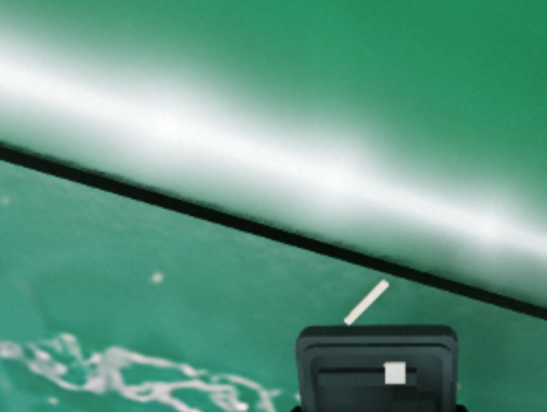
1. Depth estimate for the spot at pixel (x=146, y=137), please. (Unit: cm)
16.3 centimeters from the camera.
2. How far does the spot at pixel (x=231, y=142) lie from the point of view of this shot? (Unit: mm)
The camera is 153 millimeters from the spot at pixel (x=231, y=142).
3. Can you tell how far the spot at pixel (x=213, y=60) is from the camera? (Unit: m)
Roughly 0.147 meters from the viewpoint.
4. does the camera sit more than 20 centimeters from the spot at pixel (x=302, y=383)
no
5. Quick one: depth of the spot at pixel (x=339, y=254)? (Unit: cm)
14.3 centimeters.
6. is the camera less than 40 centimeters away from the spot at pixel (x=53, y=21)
yes
